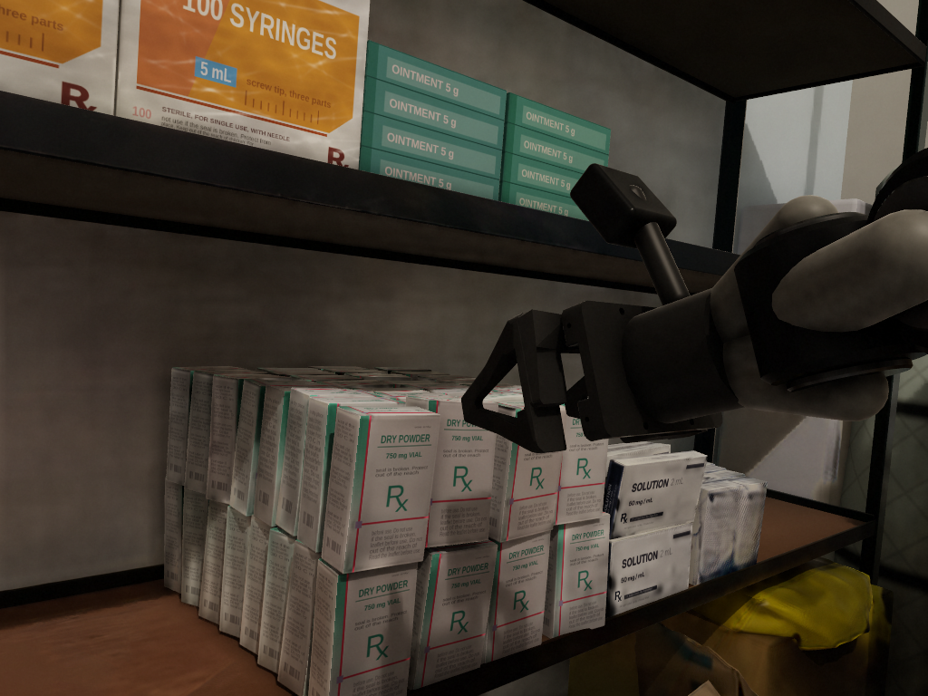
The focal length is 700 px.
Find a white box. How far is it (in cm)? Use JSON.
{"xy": [363, 512], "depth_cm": 47.6}
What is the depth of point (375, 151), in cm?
47.3
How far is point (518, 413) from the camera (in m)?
0.34
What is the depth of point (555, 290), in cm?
108.8
